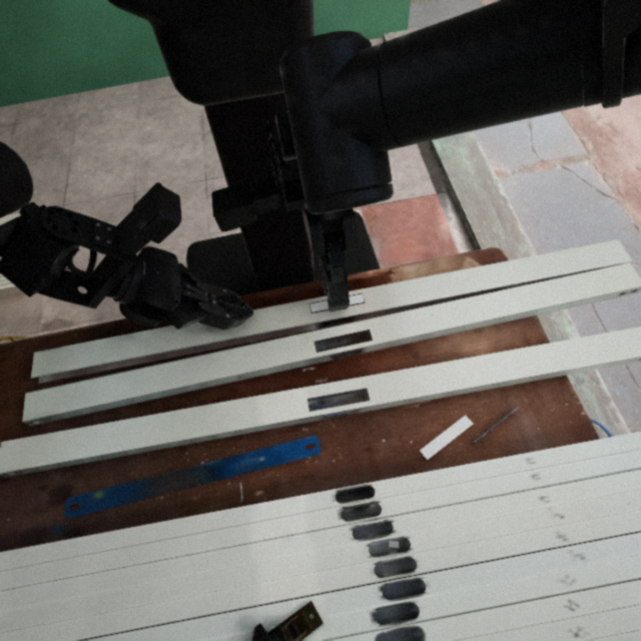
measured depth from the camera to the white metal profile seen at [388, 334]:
0.633 m
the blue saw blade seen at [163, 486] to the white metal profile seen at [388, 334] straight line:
0.339 m
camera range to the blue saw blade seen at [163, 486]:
0.567 m
